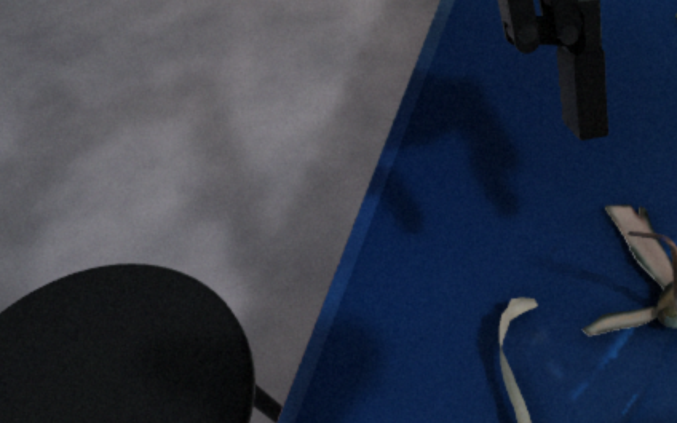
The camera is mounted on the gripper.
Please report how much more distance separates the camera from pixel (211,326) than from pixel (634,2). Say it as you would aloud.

twelve inches

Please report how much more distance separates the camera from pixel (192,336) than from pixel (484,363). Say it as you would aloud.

sixteen inches

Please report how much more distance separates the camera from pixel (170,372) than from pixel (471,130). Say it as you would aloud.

twelve inches

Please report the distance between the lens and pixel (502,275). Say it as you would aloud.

thirteen inches

